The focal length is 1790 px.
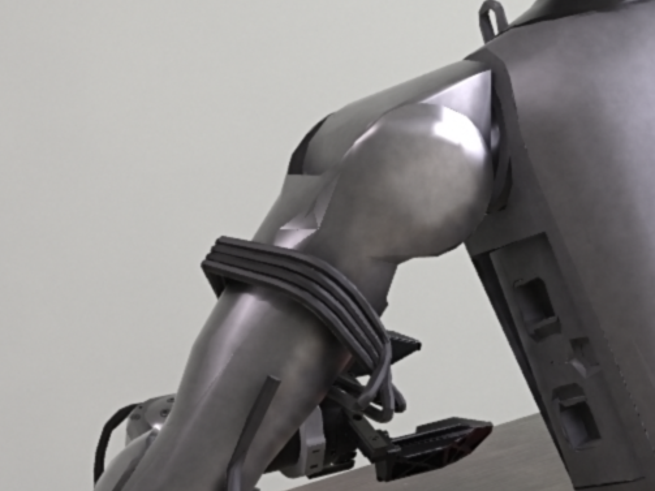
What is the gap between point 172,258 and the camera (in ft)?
8.348

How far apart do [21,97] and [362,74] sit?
0.521 metres

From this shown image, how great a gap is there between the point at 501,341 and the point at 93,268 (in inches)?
26.35

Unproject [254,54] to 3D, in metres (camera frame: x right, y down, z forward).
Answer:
(-0.105, -0.276, 2.591)

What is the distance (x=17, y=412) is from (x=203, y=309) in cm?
30.6

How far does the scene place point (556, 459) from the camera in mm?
1354

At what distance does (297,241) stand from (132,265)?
1761 mm

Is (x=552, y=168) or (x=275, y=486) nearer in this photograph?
(x=552, y=168)

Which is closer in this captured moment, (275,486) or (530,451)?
(530,451)

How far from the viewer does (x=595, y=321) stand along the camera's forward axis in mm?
780

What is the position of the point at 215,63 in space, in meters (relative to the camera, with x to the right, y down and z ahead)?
(-0.160, -0.261, 2.566)

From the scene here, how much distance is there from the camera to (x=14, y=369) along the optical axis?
2.451 metres

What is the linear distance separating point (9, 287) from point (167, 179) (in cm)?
27.3

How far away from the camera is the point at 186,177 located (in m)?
2.551

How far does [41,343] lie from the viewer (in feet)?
8.090

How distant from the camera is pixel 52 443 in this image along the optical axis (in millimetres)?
2476

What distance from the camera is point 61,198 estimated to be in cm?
247.4

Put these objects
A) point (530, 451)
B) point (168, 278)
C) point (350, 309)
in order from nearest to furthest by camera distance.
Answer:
1. point (350, 309)
2. point (530, 451)
3. point (168, 278)

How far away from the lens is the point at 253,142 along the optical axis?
2.593 metres

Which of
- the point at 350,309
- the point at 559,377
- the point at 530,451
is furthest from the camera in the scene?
the point at 530,451

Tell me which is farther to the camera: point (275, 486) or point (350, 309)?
point (275, 486)

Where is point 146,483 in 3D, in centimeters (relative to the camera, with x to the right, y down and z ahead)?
(-7.8, 10.2, 76.6)

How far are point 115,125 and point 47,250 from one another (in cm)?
20.0
